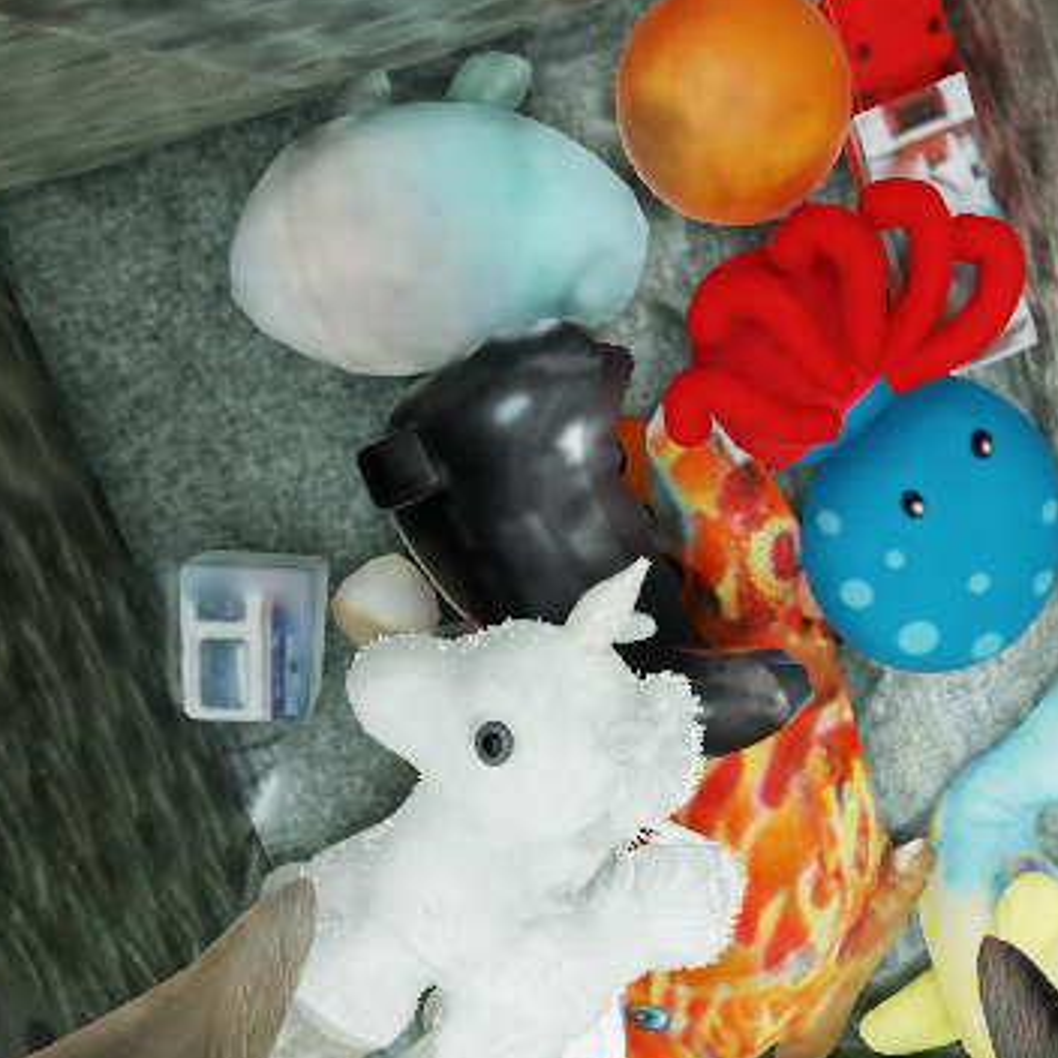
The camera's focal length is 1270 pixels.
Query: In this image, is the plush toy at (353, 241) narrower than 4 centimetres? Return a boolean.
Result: false
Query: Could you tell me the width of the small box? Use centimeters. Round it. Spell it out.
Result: four centimetres
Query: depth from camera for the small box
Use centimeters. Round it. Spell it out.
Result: forty-one centimetres
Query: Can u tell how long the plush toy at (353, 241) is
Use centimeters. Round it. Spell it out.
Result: twelve centimetres
